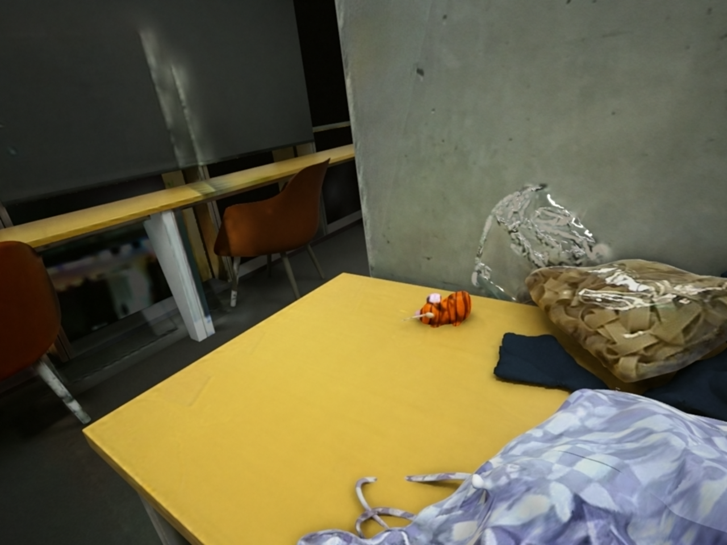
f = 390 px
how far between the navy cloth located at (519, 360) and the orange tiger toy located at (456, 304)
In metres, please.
approximately 0.119m
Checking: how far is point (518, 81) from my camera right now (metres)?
approximately 0.464m
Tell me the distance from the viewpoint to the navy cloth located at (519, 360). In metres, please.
approximately 0.420m
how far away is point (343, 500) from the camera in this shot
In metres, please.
approximately 0.307m
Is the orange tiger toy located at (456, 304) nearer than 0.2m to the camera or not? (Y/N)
N
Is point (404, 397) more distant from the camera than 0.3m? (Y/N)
Y
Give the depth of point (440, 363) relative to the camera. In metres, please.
approximately 0.453m
